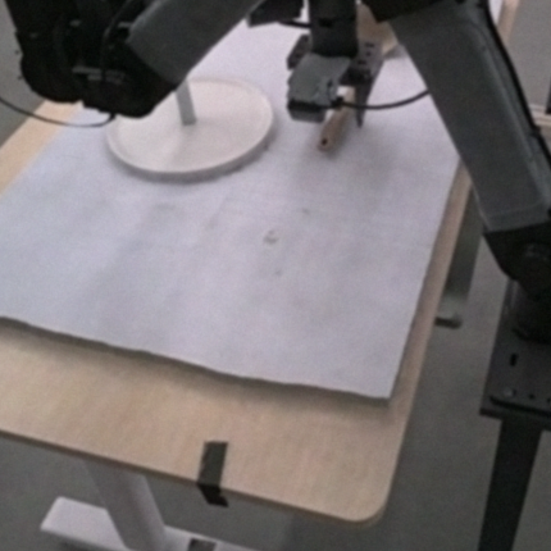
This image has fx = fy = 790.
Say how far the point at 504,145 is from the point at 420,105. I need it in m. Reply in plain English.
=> About 0.453 m apart.
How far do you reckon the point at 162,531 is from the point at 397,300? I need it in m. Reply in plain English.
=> Somewhere around 0.612 m.
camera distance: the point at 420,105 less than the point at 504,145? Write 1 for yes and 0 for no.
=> 0
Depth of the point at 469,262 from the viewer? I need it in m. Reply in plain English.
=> It's roughly 0.902 m from the lens.
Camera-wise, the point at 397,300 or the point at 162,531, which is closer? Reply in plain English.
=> It looks like the point at 397,300 is nearer.
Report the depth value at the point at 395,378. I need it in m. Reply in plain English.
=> I'd estimate 0.711 m.
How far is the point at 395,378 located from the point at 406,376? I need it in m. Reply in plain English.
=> Just about 0.024 m.
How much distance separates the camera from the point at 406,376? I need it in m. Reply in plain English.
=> Close to 0.731 m.
